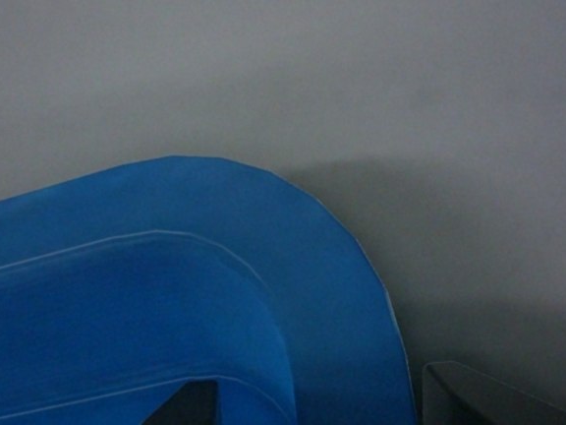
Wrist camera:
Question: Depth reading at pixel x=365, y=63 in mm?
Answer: Approximately 161 mm

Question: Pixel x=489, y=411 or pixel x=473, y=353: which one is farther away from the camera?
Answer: Pixel x=473, y=353

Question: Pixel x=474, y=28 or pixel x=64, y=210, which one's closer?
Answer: Pixel x=64, y=210

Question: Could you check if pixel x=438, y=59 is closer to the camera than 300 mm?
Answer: Yes

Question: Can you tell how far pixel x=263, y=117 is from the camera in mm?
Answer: Approximately 165 mm

